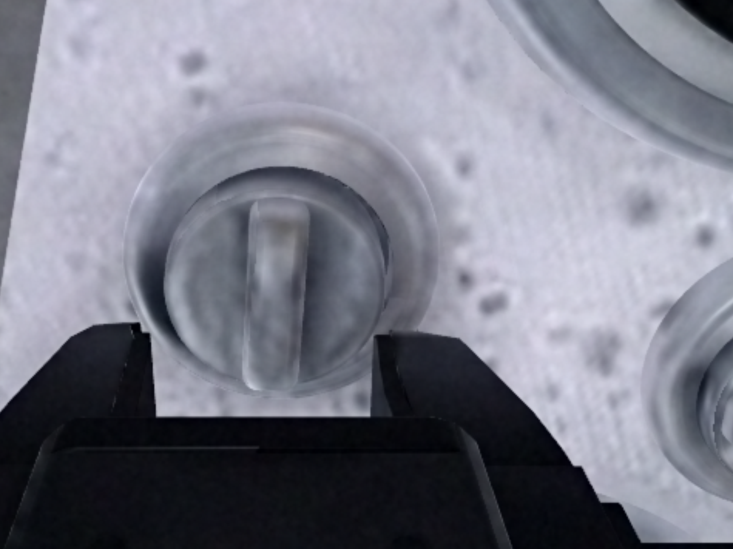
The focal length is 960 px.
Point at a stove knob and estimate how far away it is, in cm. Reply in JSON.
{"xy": [241, 303], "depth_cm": 15.3}
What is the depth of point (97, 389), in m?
0.110
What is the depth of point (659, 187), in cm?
15.9
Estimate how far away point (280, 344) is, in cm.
14.5
